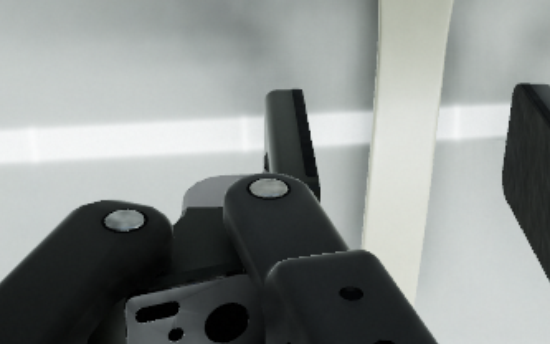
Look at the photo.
Which is closer: the spot at (430, 101), the spot at (9, 320)? -> the spot at (9, 320)
Work out how far the spot at (68, 234) is from the camera's viewpoint. -> 11.7 cm
I need the actual distance from the spot at (9, 320) to the spot at (430, 101), not the on-screen one. -> 9.1 cm
So how far away from us is the spot at (202, 111) in this picture? -> 17.9 cm
From the camera's point of view, is the spot at (537, 157) or the spot at (354, 124) farther away? -> the spot at (354, 124)
How far is the spot at (68, 234) located from the spot at (354, 124)? -> 7.7 cm
The spot at (25, 47) is less than 7.6 cm from camera, true? -> no
